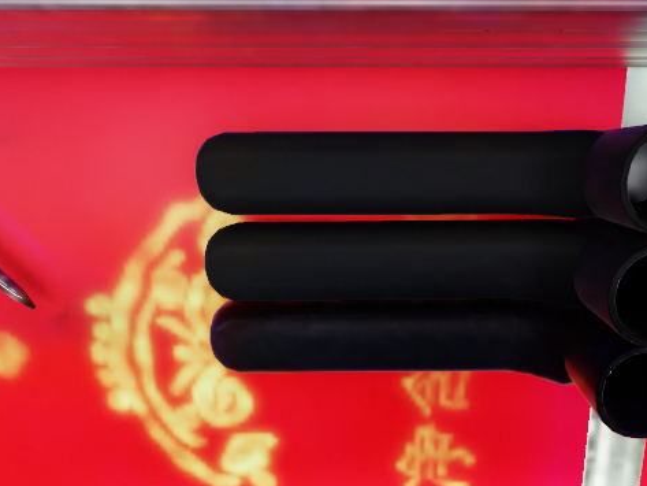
Query: How far would I have to move to get from the point at (353, 21) to the point at (319, 337) in a straight line (cm)? Number only.
Result: 8
Query: Is the camera more than 6cm away from the point at (367, 140)? Answer yes or no.
Result: Yes.
Query: Tell me which of the point at (586, 195) and the point at (319, 337) is more distant from the lens.
Result: point at (319, 337)
Query: depth of the point at (344, 180)
Measure in cm. Number only.
Result: 13
